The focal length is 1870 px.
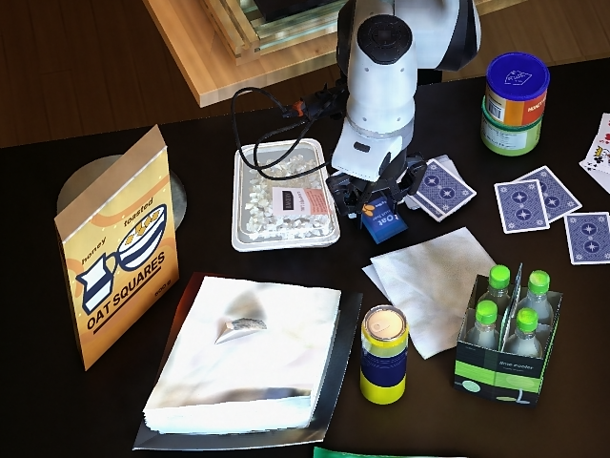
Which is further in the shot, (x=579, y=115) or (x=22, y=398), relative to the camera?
(x=579, y=115)

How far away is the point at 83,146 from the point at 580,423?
816 millimetres

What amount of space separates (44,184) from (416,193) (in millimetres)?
524

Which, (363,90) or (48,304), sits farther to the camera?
(48,304)

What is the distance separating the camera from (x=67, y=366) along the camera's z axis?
7.998 ft

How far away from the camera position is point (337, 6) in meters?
2.741

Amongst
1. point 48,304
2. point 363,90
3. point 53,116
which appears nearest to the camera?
point 363,90

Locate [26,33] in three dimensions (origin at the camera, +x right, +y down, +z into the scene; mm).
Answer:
(-570, -399, 3822)

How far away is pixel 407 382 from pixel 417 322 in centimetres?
9.1

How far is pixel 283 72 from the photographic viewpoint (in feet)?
8.947

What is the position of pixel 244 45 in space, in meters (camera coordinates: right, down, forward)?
(-0.087, -0.265, 2.697)

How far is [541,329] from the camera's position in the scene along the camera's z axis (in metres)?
2.347

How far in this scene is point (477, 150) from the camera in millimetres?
2663

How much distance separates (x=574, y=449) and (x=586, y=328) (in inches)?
7.45

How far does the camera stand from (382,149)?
7.808 ft

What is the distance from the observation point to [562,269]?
2.530m

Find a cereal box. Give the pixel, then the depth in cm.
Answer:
[117,276], 237.1 cm

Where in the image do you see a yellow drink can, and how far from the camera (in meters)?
[378,337], 2.292 meters

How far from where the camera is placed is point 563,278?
2522 mm
